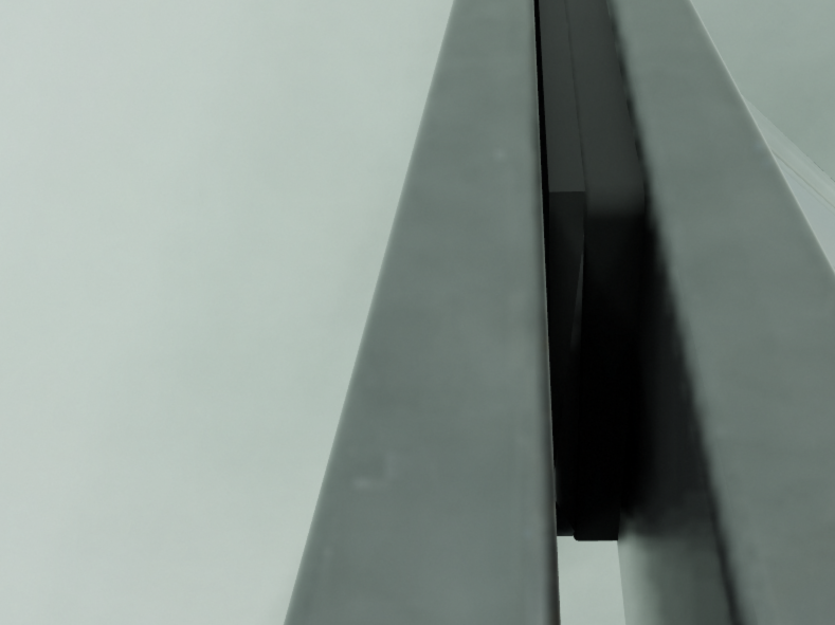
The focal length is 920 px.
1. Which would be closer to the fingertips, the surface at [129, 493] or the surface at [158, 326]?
The surface at [158, 326].
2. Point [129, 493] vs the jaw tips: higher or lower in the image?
Lower.
